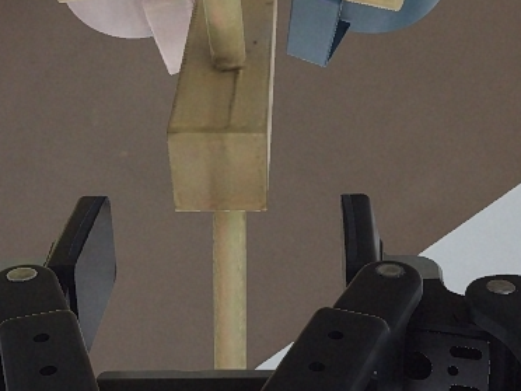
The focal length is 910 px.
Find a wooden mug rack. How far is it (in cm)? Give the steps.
Location: (233, 4)
Endpoints: (168, 121), (271, 131)
Size in pixels = sqrt((271 - 168)^2 + (131 - 121)^2) = 103 px
Real size: about 2.6 cm
Depth = focal length * real size / size in pixels = 910 * 2.6 / 103 = 23.0 cm
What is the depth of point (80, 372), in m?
0.130
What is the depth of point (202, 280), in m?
0.710
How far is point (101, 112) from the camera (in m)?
0.617
